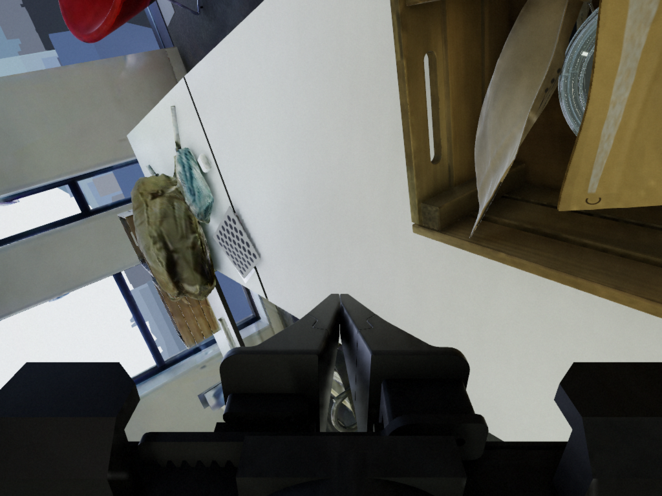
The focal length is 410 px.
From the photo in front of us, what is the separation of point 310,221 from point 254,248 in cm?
43.2

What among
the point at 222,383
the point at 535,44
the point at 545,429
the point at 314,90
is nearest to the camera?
the point at 222,383

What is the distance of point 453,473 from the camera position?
0.279 feet

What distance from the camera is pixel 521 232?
335 millimetres

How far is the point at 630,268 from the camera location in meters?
0.268

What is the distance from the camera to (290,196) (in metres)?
0.910

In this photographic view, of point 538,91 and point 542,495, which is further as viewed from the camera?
point 538,91

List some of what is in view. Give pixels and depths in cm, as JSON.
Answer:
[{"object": "paper bag", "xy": [527, 84], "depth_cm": 25.3}, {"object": "olive green backpack", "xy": [186, 259], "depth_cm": 158.0}]

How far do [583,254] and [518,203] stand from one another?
3.85 inches

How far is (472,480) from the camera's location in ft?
0.354

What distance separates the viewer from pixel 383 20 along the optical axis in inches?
19.29

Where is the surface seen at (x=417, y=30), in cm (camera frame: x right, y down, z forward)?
(6.6, -16.6, 31.0)

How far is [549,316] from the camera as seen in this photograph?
0.469 metres

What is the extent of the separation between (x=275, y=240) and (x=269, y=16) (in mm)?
562

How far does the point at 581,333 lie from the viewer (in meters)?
0.444

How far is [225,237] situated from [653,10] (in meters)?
1.321

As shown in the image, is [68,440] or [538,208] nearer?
[68,440]

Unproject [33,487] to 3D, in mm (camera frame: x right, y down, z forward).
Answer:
(-68, 55, 92)
